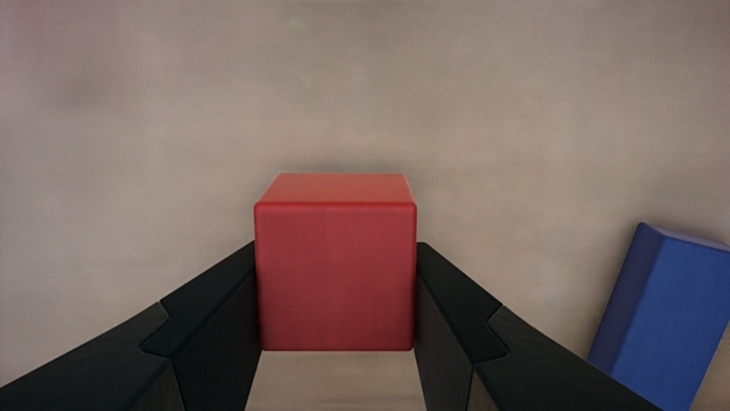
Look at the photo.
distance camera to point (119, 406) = 6.1 cm.
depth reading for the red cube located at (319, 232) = 10.2 cm.
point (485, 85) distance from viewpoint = 14.4 cm.
